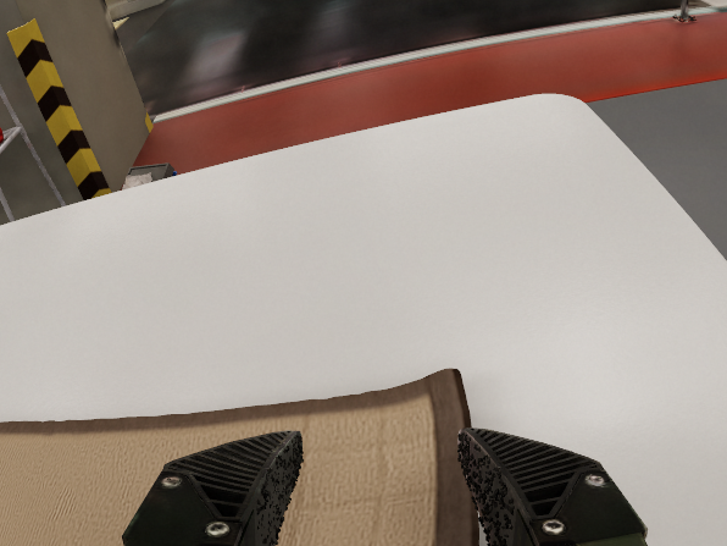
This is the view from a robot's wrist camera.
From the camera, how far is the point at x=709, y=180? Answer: approximately 161.6cm
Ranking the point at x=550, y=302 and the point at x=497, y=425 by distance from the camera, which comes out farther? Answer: the point at x=550, y=302
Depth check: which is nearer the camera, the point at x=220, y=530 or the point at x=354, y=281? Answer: the point at x=220, y=530
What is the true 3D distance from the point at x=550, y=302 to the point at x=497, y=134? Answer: approximately 19.4cm
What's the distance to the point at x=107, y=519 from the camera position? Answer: approximately 25.4cm
